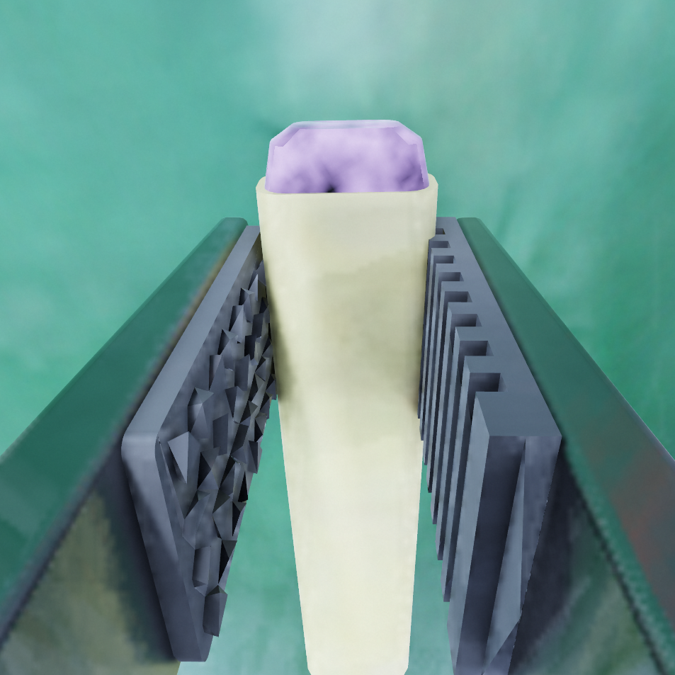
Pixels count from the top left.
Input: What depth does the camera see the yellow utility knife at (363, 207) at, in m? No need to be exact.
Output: 0.05 m from the camera.
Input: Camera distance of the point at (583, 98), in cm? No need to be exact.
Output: I'd say 12 cm.
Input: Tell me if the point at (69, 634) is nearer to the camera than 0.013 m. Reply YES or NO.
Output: NO
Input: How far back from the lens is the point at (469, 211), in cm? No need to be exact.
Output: Looks like 13 cm.
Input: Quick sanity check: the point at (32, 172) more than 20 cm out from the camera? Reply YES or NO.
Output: NO
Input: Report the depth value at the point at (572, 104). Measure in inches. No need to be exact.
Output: Somewhere near 5 in.
